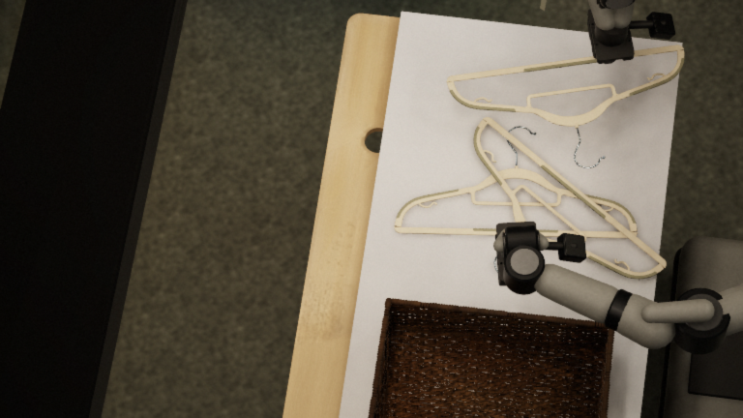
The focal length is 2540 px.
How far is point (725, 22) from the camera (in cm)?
529.1
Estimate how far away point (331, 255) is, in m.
4.419
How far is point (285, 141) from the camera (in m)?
5.204
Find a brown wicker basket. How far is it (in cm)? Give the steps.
Location: (483, 332)
Opposite edges: (377, 357), (610, 383)
Apparent span = √((610 - 377)² + (383 - 357)²) = 234 px
Actual span ≈ 39.1 cm
Distance = focal length · actual span / apparent span = 2540 · 39.1 / 234 = 424.4 cm
